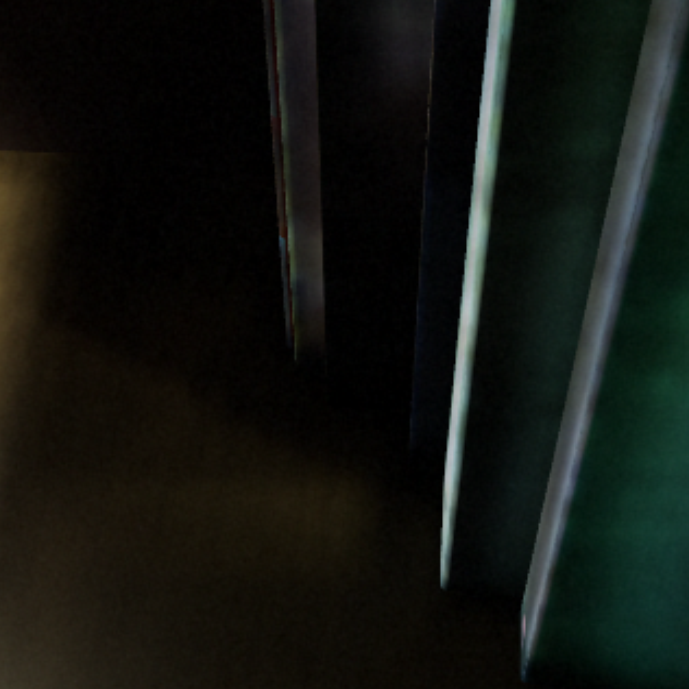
Has the spot at (175,441) got more than 13 centimeters of space between it and the camera?
yes
Tell me the distance from the camera to the spot at (77,565).
around 28.0 centimeters
The spot at (175,441) is how far from the spot at (5,506)?
around 3.9 centimeters
What is the true 3D distance from the spot at (358,86) to the spot at (164,520)?
around 11.1 centimeters
Next: the spot at (5,506) or the spot at (358,86), which is closer to the camera?
the spot at (358,86)
I need to know which is nearer the camera, the spot at (164,520) or the spot at (629,487).
the spot at (629,487)
What is the distance between the camera and the spot at (27,397)?
around 29.9 centimeters
How much is the distance from the spot at (629,487) to the spot at (77,565)?
around 12.6 centimeters
